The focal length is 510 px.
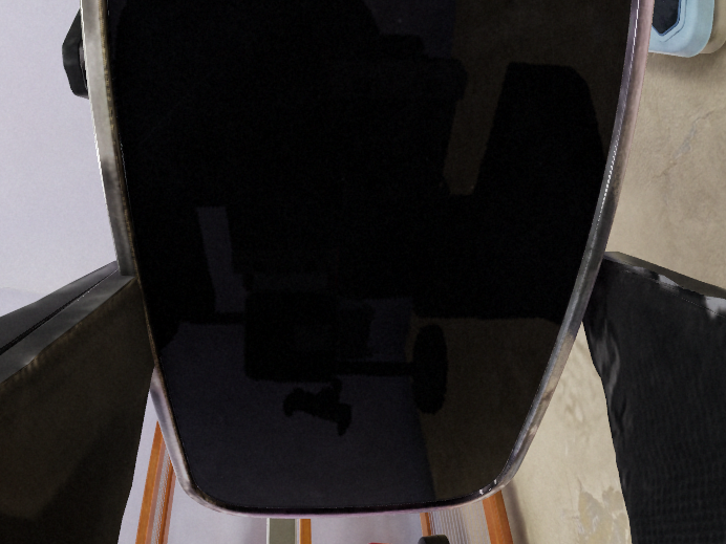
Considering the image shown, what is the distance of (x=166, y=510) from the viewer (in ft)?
1.476

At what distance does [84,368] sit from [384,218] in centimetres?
4.3

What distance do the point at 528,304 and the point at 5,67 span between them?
778mm

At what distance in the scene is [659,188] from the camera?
0.712 ft

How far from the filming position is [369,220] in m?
0.068

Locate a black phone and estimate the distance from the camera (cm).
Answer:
[417,39], 5.5 cm

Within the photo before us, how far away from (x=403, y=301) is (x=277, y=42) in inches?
1.65

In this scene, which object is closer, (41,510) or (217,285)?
(41,510)

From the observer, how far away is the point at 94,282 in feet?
0.214

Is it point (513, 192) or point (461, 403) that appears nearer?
point (513, 192)

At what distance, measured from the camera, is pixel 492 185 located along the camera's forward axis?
0.067 metres

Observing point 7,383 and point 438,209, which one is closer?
point 7,383

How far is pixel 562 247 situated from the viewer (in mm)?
75

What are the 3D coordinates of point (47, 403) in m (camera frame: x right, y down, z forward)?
(-0.032, 0.015, 0.045)

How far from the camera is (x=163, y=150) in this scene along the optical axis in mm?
60

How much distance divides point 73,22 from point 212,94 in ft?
0.201

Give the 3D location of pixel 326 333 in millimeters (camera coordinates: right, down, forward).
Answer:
(-6, 10, 79)

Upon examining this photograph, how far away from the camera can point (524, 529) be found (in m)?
0.335
